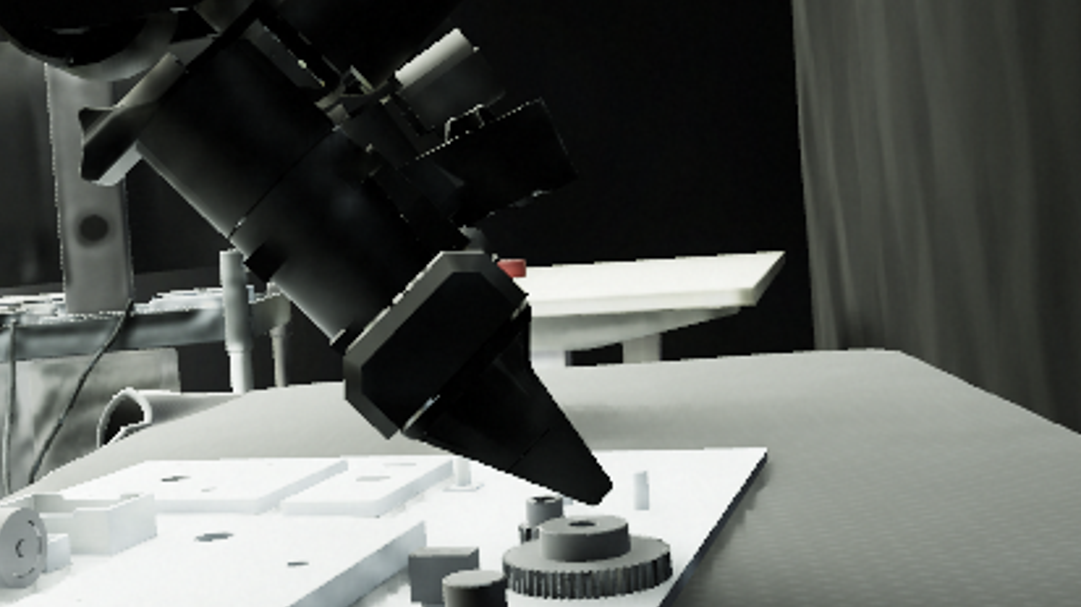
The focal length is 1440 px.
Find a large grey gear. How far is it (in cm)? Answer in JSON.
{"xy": [579, 550], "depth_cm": 51.4}
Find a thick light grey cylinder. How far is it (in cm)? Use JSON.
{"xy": [9, 550], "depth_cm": 57.1}
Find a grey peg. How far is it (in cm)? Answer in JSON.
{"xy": [488, 603], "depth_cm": 36.4}
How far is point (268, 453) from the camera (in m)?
0.936
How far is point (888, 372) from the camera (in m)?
1.125
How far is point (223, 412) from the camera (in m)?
1.186
